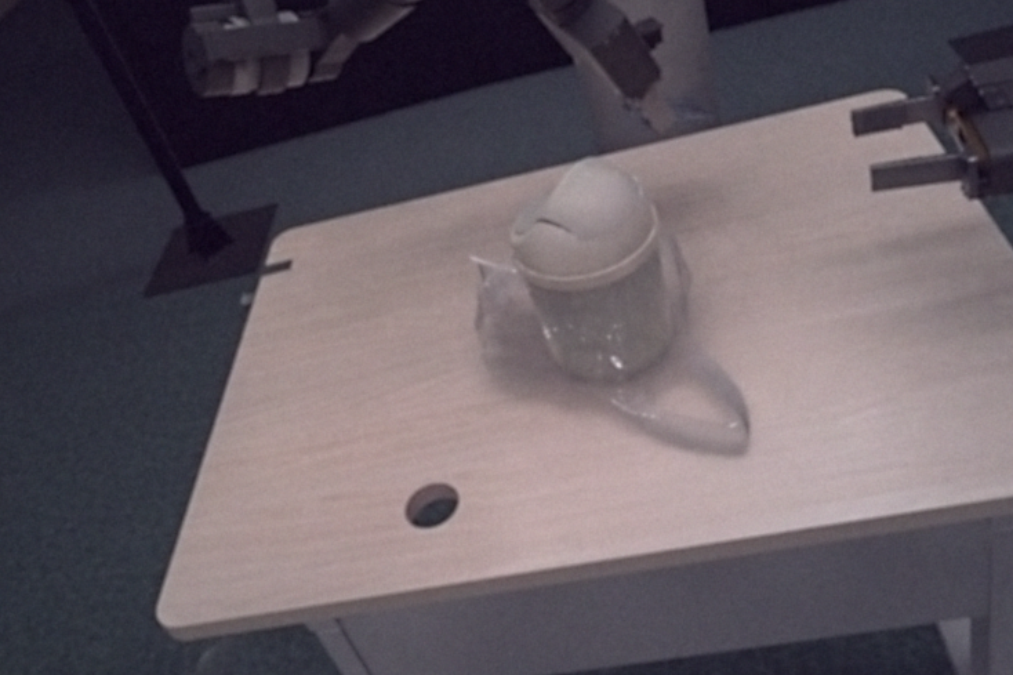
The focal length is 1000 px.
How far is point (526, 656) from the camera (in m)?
1.166
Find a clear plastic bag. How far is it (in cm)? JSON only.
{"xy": [522, 330], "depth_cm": 90.5}
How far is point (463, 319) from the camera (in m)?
1.080
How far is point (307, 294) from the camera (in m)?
1.206
